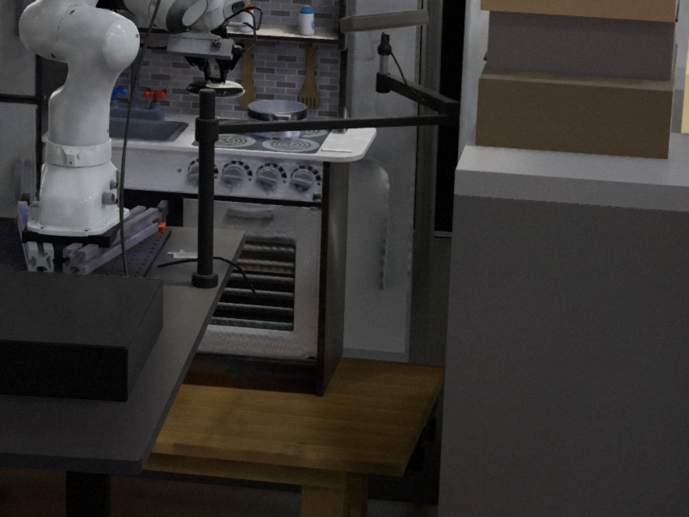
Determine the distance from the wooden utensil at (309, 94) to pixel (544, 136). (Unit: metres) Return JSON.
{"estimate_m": 1.08}
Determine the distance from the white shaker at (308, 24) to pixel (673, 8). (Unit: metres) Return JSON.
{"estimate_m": 1.11}
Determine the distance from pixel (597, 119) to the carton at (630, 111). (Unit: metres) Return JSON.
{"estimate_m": 0.06}
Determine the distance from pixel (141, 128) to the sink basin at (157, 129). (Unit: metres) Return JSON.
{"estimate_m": 0.03}
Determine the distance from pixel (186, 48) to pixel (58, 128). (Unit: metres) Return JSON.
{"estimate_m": 0.53}
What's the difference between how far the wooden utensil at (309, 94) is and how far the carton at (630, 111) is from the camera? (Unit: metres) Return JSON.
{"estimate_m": 1.02}
